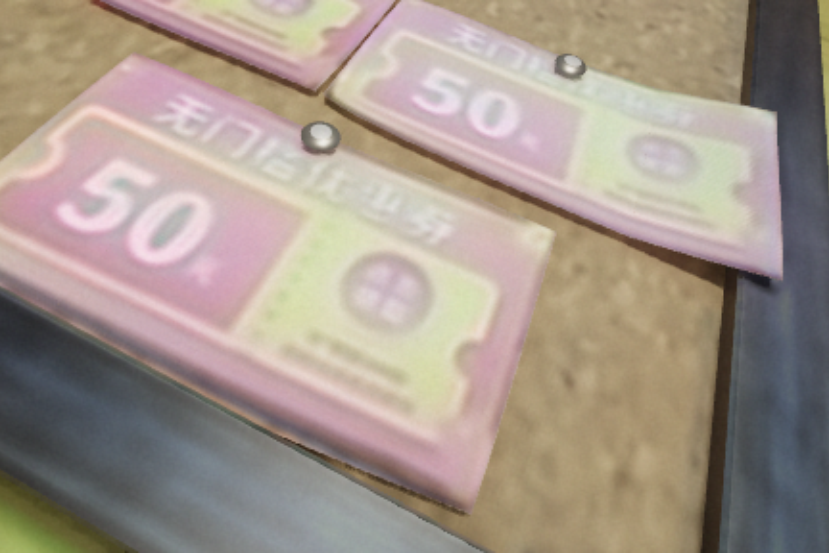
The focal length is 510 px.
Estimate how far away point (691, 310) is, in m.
0.126
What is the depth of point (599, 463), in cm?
10.3
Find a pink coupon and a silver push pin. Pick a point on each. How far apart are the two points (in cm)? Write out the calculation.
Pink coupon: at (547, 110), depth ≈ 15.6 cm
Silver push pin: at (313, 131), depth ≈ 13.4 cm
Gap in the image plane ≈ 7.1 cm
Depth gap = 15.6 - 13.4 = 2.2 cm
Distance = √(gap in the image plane² + depth gap²) = √(7.1² + 2.2²) = 7.4 cm
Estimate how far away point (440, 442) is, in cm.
9.8
